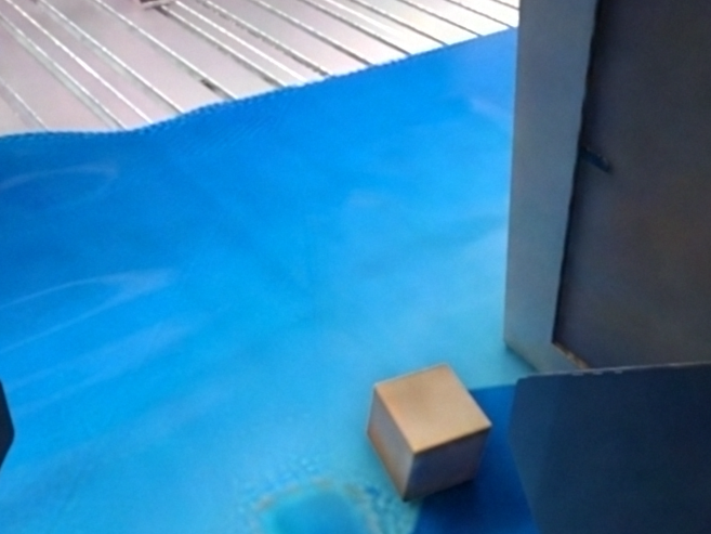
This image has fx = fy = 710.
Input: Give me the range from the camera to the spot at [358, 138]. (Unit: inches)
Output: 17.5 inches
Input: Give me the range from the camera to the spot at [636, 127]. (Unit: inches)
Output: 7.5 inches
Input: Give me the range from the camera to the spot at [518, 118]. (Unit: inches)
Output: 8.7 inches
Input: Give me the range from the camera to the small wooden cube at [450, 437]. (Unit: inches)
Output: 9.4 inches
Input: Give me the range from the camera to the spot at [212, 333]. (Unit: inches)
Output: 12.0 inches
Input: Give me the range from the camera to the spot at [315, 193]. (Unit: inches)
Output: 15.5 inches
